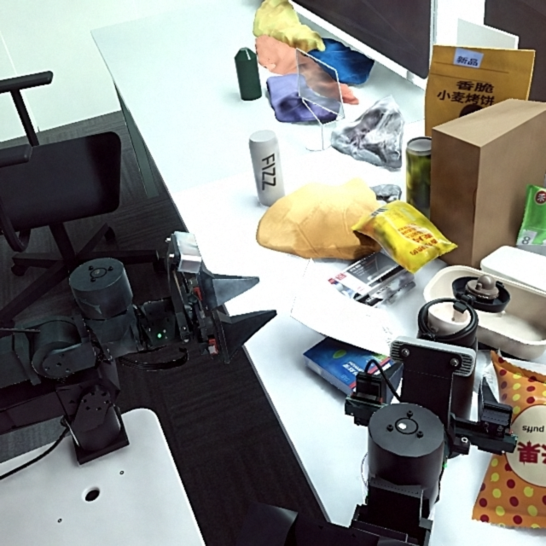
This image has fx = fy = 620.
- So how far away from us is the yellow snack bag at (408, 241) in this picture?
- 0.96 metres.
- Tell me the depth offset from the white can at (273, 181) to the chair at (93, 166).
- 0.84 metres.
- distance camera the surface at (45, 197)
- 1.93 metres.
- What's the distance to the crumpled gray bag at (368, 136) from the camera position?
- 1.36 metres.
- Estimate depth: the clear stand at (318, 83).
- 1.31 metres.
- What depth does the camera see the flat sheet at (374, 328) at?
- 0.91 metres.
